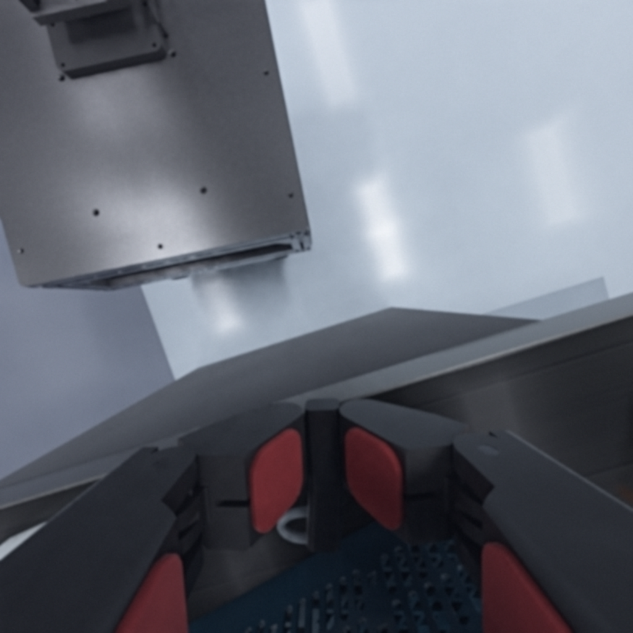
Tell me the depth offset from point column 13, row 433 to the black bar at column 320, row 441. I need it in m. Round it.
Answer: -0.74
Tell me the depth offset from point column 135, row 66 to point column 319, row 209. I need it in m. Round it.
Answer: 0.42
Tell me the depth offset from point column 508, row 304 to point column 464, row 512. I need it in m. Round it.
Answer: -0.75
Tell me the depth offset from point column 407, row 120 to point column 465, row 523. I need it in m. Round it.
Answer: -0.71
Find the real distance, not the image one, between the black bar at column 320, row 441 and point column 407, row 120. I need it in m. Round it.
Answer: 1.02
